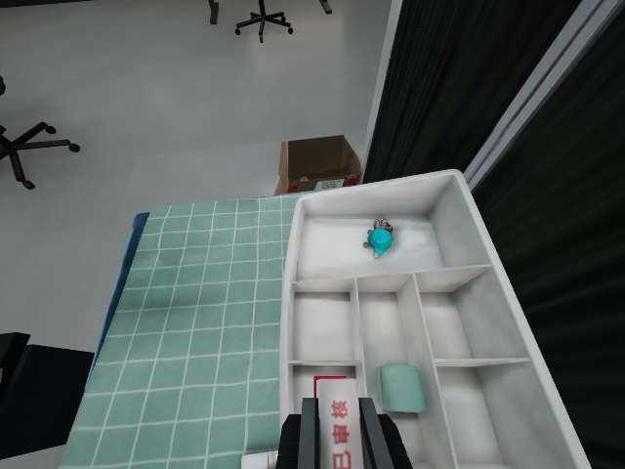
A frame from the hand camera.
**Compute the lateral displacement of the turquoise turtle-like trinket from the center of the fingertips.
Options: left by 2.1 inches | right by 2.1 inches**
right by 2.1 inches

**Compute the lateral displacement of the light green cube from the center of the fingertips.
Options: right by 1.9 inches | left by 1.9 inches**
right by 1.9 inches

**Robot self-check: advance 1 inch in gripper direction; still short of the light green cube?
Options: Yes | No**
Yes

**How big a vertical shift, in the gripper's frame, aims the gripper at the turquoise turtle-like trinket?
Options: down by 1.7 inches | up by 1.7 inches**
up by 1.7 inches

